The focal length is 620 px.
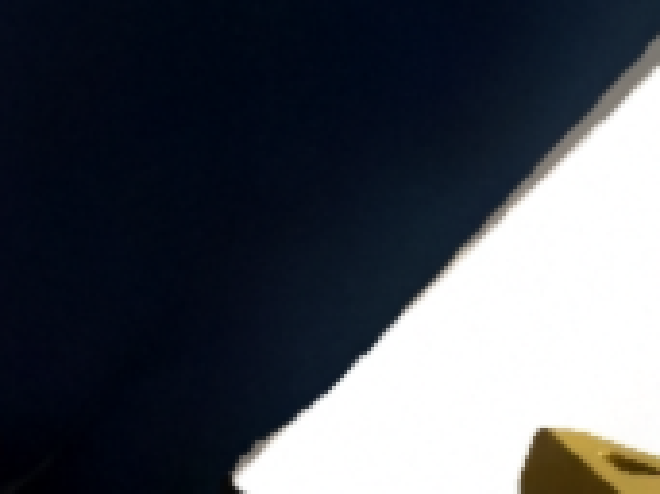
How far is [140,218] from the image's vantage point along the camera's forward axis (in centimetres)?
24.4

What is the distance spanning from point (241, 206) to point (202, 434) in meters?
0.10

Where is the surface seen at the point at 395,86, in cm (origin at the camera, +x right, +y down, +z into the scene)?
(2.3, -6.2, 25.4)

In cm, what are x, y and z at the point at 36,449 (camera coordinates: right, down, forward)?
(-11.9, 8.2, 23.1)

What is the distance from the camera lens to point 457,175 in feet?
0.90

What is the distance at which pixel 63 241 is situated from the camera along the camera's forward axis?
0.23 m

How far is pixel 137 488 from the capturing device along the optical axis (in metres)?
0.27

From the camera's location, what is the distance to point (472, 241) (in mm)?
300

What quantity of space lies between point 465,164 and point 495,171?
0.053 feet

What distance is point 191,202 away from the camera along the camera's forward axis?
251 mm

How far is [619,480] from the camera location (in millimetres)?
78

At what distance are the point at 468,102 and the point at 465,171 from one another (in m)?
0.03

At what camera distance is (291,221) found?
26.6cm

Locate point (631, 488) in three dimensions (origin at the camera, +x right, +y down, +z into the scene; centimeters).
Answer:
(3.4, 2.9, 7.6)

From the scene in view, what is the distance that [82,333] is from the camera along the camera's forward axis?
0.23m
